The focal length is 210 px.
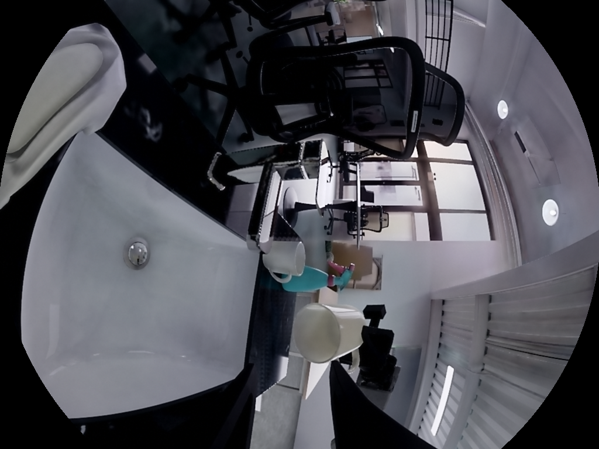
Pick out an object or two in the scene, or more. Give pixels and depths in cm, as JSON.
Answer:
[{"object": "chrome tap lever", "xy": [313, 148], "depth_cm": 24.6}, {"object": "white mug", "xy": [312, 334], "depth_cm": 29.6}, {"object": "office chair", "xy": [324, 80], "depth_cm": 62.9}]

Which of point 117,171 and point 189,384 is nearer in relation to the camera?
point 117,171

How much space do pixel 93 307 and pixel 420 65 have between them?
897 millimetres

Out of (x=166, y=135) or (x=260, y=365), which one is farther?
(x=260, y=365)

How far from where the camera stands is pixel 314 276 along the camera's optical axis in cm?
55.0

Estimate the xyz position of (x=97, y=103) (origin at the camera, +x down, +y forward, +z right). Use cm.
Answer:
(-8.2, 7.5, -13.7)

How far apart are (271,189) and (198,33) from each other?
1235mm

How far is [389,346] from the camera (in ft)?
0.906

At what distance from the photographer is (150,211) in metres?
0.296

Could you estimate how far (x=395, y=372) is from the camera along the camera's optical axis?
0.340m

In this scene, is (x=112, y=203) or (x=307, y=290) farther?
(x=307, y=290)

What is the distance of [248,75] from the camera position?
23.56 inches

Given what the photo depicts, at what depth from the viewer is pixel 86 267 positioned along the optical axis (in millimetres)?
192

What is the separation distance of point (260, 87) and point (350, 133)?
1.425 ft

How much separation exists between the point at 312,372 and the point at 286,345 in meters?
1.206

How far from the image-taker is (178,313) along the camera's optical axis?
1.211ft

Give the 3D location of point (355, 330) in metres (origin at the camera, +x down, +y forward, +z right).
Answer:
(0.144, 0.251, 0.077)

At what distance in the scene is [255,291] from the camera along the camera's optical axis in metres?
0.443
